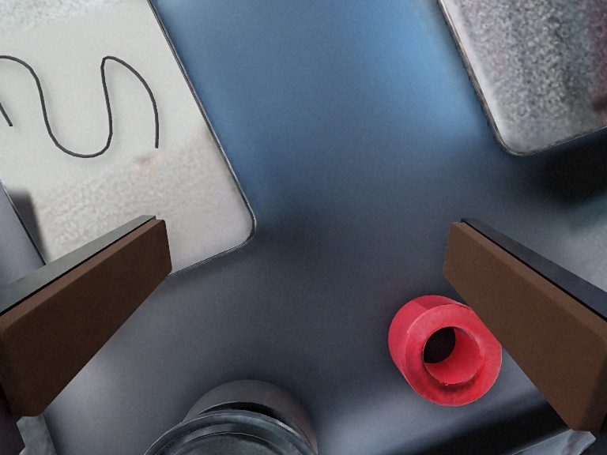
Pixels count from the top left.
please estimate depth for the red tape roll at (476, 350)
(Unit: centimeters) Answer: Looks like 9.8 cm.
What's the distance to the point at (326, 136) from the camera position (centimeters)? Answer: Around 11.3 cm.
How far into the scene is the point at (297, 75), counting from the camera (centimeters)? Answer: Depth: 11.3 cm.
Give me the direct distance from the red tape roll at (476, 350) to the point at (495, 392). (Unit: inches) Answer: Around 1.1 in.
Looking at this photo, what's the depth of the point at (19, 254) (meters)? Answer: Somewhere near 0.111 m.
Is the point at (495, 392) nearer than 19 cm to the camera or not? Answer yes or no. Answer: Yes
